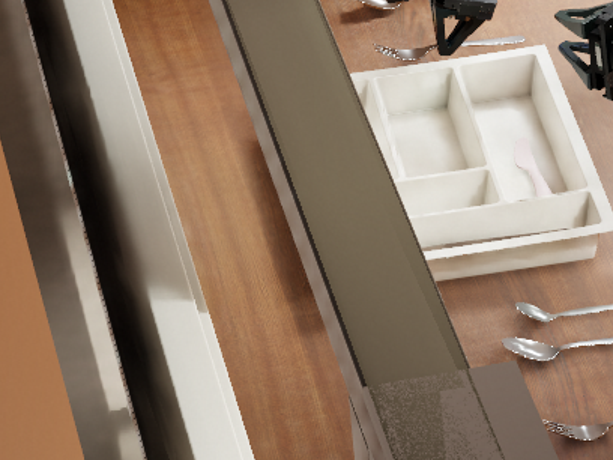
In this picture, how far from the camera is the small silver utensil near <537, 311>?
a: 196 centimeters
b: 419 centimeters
b

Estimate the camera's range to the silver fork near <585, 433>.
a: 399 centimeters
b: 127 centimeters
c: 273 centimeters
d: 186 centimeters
a

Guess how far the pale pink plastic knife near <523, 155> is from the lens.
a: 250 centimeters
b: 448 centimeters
b

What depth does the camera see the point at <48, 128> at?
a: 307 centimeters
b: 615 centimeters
b

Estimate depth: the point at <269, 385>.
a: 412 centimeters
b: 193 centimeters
a

